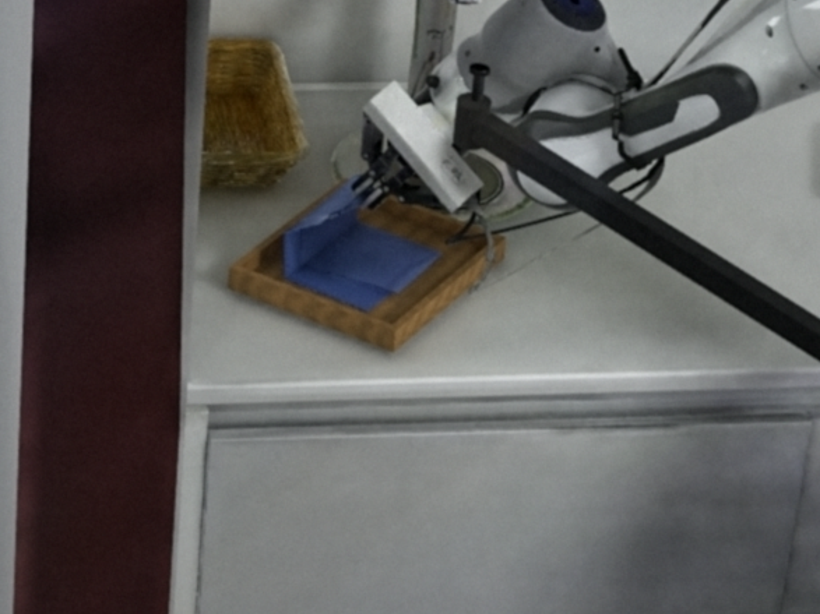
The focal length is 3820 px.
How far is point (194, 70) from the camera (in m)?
3.429
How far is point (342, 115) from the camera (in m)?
4.090
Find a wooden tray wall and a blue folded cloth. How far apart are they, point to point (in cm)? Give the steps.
Wooden tray wall: at (358, 320), depth ~ 369.4 cm
Blue folded cloth: at (330, 239), depth ~ 382.6 cm
Gap in the image plane ~ 8.6 cm
Depth gap = 382.6 - 369.4 = 13.2 cm
Straight-line distance = sqrt(gap in the image plane**2 + depth gap**2) = sqrt(8.6**2 + 13.2**2) = 15.8 cm
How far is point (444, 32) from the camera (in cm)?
398.9
